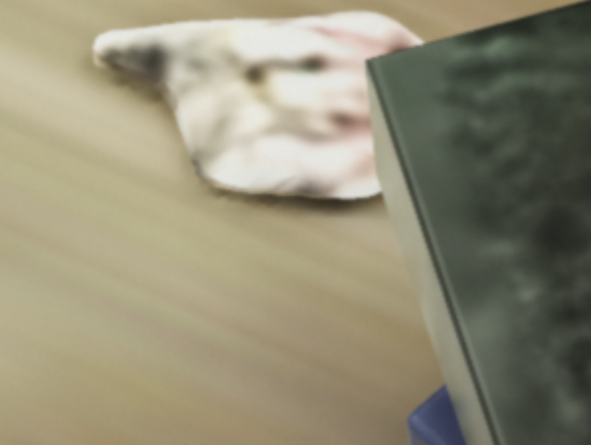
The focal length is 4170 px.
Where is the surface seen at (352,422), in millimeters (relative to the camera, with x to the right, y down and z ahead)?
(7, 23, 482)

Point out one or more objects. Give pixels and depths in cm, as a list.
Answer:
- small crumpled wrapper (289, 82): 49.7 cm

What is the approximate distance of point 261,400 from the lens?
48.4 centimetres

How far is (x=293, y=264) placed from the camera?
493mm

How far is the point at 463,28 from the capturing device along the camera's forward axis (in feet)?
1.668

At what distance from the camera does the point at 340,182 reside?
49.3 cm

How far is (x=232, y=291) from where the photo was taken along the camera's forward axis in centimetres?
49.2

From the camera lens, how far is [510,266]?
37.4 centimetres

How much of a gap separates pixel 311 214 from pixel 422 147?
0.382 feet

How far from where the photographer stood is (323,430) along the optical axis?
48.2 cm

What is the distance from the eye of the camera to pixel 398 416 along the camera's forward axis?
482 millimetres

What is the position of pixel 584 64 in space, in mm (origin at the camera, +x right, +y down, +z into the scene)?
(27, -15, 384)
